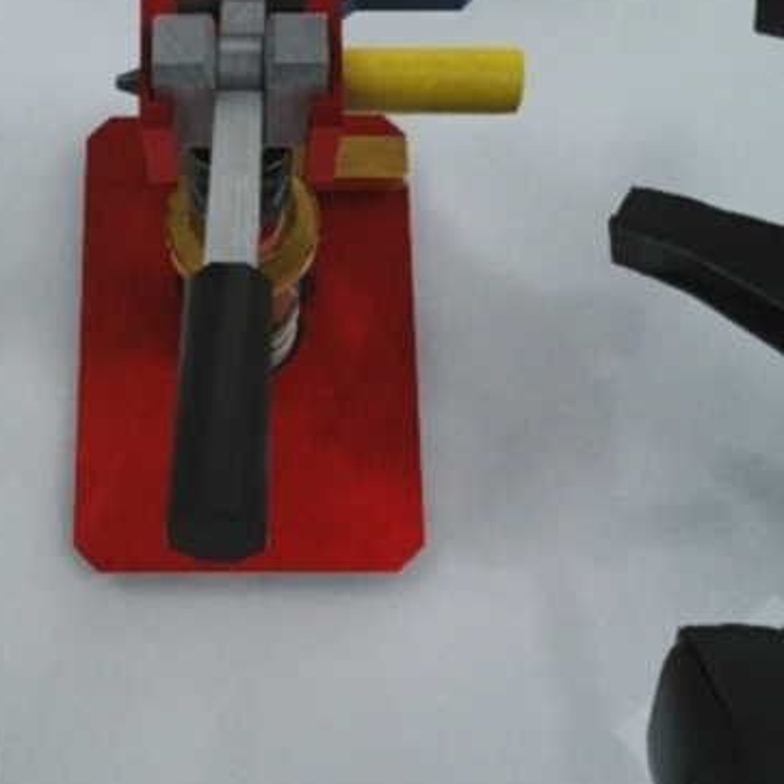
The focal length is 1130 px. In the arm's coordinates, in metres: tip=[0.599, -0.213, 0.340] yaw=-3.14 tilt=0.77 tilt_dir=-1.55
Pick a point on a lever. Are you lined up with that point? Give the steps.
Lever: at (228, 416)
Spot straight below the gripper: (271, 707)
Gap right in the image ≈ -0.010 m
Gap up in the image ≈ 0.045 m
Image right, in the arm's axes = (cos(yaw), sin(yaw)) = (cos(-3.14), sin(-3.14)) = (-1.000, -0.002)
Image up, in the arm's axes = (-sin(yaw), cos(yaw)) = (0.002, -1.000)
Move = gap right × image right + gap up × image up = -0.010 × (-1.000, -0.002) + 0.045 × (0.002, -1.000) = (0.010, -0.045) m
Target = tip + move = (0.599, -0.213) + (0.010, -0.045) = (0.609, -0.258) m
Distance to move = √(0.010² + (-0.045)²) = 0.046 m
Lined up (within 0.02 m)? 0.046 ≥ 0.02, so no
